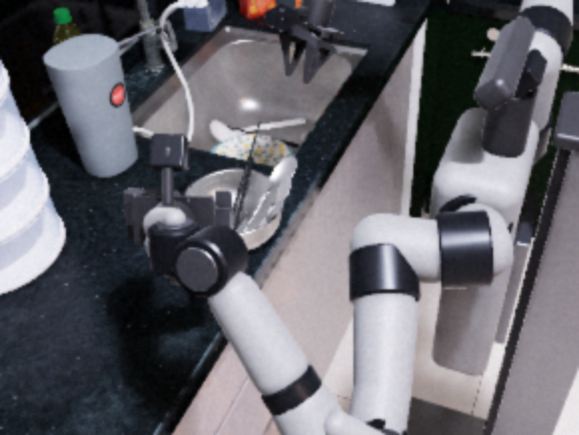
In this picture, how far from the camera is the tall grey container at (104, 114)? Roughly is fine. about 51 inches
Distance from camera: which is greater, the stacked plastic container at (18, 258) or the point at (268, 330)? the stacked plastic container at (18, 258)
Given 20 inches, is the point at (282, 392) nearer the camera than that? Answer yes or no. no
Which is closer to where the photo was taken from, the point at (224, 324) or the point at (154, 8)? the point at (224, 324)
